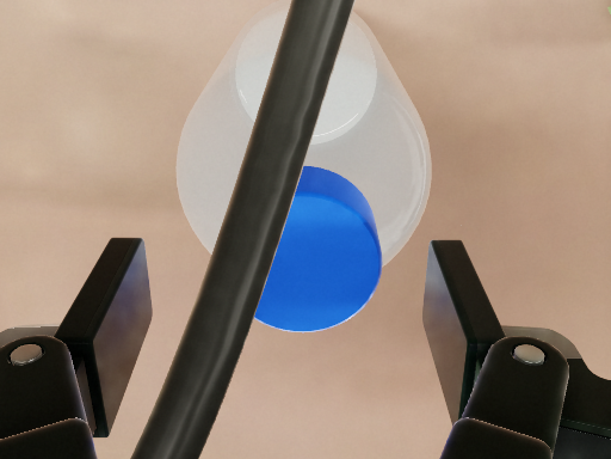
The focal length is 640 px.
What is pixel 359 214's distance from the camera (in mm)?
145

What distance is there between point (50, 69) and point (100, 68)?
26 mm

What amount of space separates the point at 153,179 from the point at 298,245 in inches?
9.10

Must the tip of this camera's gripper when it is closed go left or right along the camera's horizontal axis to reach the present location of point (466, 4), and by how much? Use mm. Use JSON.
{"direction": "right", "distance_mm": 84}

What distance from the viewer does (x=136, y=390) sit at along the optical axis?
425mm

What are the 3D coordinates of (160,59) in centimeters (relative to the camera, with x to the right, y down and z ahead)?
(-7.5, -8.8, 33.1)

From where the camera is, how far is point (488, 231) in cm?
37.3

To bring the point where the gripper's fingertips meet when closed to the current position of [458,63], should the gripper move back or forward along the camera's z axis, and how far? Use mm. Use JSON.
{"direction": "forward", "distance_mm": 185}

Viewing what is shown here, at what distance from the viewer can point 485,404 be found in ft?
0.284

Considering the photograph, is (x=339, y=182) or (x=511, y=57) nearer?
(x=339, y=182)

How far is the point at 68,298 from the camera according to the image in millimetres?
395

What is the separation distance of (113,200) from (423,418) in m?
0.249

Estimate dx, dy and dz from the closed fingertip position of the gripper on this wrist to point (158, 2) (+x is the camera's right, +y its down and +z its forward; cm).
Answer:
(-6.9, -12.2, 17.2)

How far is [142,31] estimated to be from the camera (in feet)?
1.067

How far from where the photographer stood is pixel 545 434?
0.268 ft

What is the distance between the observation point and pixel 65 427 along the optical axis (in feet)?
0.253

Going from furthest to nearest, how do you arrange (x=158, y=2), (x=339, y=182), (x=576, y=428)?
1. (x=158, y=2)
2. (x=339, y=182)
3. (x=576, y=428)

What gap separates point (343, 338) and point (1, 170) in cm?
22.5

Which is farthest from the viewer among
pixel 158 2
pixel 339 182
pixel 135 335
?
pixel 158 2

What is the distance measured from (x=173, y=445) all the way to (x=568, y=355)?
75mm

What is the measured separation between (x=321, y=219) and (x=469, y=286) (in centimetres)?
3.9

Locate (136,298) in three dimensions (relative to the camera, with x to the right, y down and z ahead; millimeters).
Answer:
(-35, 14, 132)

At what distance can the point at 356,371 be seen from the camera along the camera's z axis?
0.418 m

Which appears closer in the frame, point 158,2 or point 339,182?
point 339,182

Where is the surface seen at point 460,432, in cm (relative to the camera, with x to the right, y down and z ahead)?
(1.9, 2.4, 7.7)

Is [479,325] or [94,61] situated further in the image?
[94,61]

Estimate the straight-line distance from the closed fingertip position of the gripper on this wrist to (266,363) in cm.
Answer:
28.1
